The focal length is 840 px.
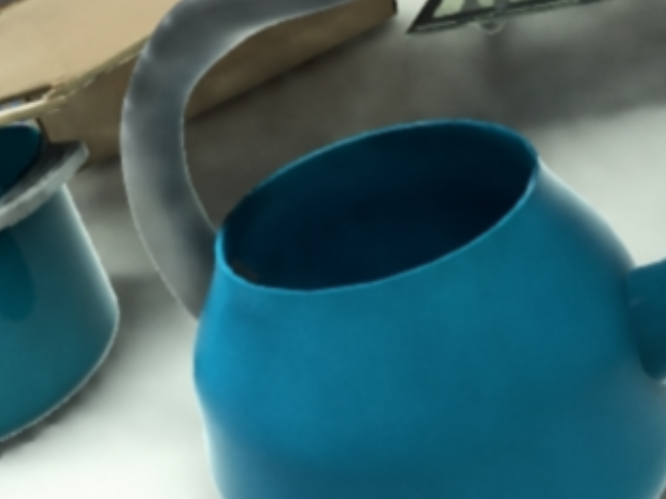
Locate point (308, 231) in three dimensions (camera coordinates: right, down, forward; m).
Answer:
(-0.008, -0.005, 0.254)

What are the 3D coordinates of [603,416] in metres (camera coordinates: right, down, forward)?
(0.053, 0.033, 0.175)

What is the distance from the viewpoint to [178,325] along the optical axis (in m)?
0.319

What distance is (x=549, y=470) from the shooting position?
6.73 inches

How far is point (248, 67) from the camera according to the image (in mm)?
520

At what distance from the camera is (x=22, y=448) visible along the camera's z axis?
27.8 cm

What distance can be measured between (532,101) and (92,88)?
237 mm

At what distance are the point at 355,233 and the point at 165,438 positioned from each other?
0.289 feet

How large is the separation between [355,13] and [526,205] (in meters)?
0.391

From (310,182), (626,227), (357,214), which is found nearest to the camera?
(310,182)

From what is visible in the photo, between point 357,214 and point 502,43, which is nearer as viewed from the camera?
point 357,214

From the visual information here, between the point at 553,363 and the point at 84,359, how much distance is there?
179 millimetres

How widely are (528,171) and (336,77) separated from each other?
30.1 centimetres

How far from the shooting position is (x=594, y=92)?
1.268 ft

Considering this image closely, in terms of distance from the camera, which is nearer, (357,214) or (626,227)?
(357,214)

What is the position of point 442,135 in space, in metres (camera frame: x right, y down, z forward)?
(0.027, -0.029, 0.224)

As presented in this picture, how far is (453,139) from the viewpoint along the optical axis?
22.3 centimetres

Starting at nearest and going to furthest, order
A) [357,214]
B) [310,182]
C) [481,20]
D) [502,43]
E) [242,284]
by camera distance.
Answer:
1. [242,284]
2. [310,182]
3. [357,214]
4. [481,20]
5. [502,43]

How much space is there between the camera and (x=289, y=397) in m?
0.174

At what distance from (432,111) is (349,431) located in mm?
275

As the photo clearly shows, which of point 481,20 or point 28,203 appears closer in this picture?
point 28,203

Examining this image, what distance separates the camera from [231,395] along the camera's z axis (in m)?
0.186

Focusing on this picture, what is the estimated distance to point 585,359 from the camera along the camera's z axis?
0.564 ft
